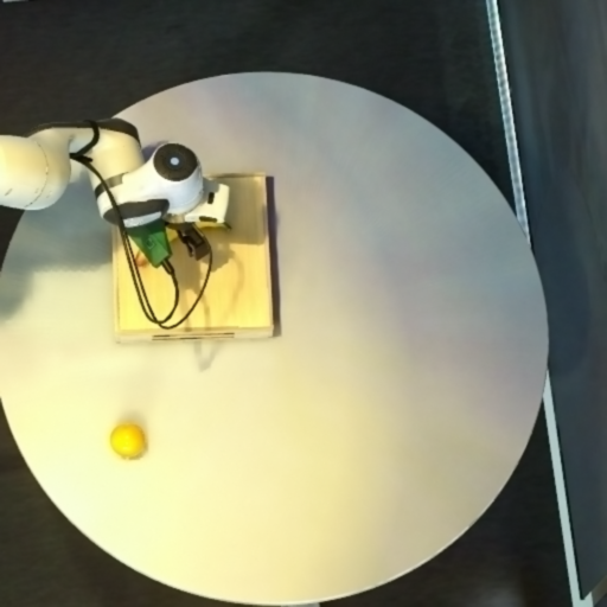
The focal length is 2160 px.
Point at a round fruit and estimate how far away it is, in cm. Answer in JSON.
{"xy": [133, 442], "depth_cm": 376.3}
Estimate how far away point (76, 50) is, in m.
4.85
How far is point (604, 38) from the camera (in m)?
3.89
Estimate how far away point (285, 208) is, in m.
3.97
